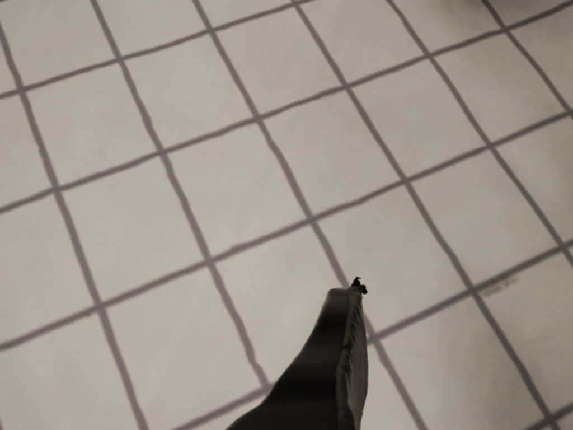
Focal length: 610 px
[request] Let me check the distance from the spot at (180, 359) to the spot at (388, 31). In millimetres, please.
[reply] About 160 mm, straight-line.
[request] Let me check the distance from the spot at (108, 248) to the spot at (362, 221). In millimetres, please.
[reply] About 90 mm, straight-line.
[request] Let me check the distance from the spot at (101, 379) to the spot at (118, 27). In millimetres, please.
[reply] About 143 mm, straight-line.
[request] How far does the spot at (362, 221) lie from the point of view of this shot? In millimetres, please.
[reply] Roughly 221 mm.
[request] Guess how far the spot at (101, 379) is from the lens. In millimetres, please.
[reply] The camera is 192 mm from the spot at (101, 379).
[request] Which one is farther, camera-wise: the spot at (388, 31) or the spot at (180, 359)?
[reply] The more distant is the spot at (388, 31).
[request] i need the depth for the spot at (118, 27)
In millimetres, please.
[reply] Estimated at 252 mm.
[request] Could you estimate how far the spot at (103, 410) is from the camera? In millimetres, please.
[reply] Estimated at 189 mm.
